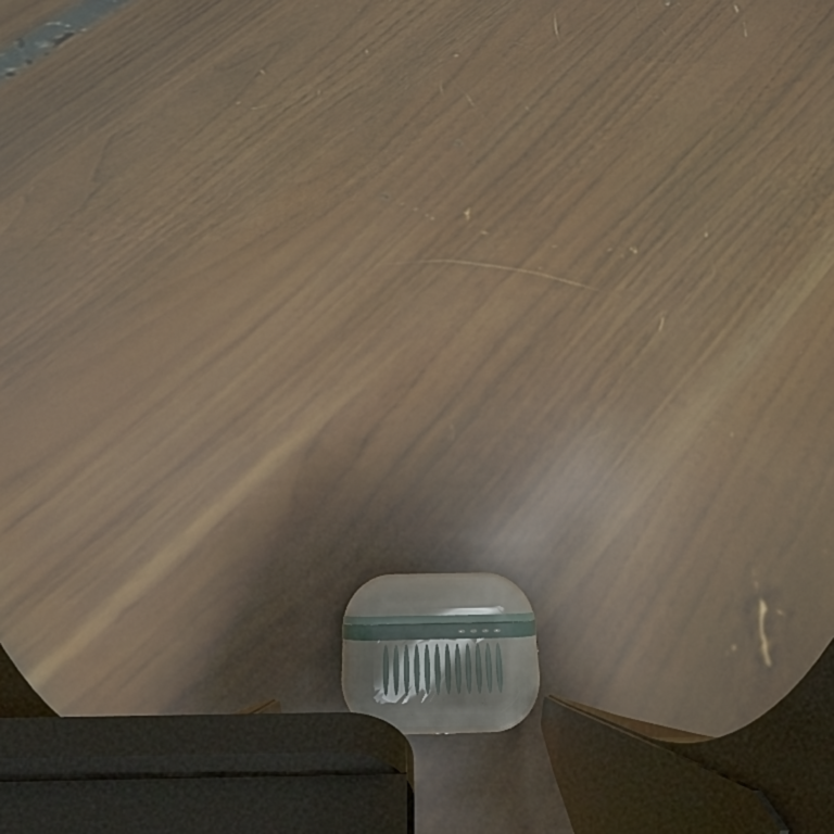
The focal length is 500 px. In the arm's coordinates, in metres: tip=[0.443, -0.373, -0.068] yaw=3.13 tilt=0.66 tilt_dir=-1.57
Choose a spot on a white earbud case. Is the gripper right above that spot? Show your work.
White earbud case: pixel (482, 653)
Going straight down, the gripper lands at: (413, 695)
Offset right in the image: about 0.021 m
Offset up in the image: about 0.015 m
Image right, in the arm's axes = (cos(yaw), sin(yaw)) = (cos(3.13), sin(3.13)) = (-1.000, 0.012)
Image up, in the arm's axes = (-sin(yaw), cos(yaw)) = (-0.012, -1.000)
Move = offset right * image right + offset up * image up = 0.021 * (-1.000, 0.012) + 0.015 * (-0.012, -1.000) = (-0.021, -0.015) m
Target = tip + move = (0.443, -0.373) + (-0.021, -0.015) = (0.422, -0.388) m
Distance to move = sqrt((-0.021)^2 + (-0.015)^2) = 0.026 m
Lined up (within 0.02 m)? 0.026 >= 0.02, so no
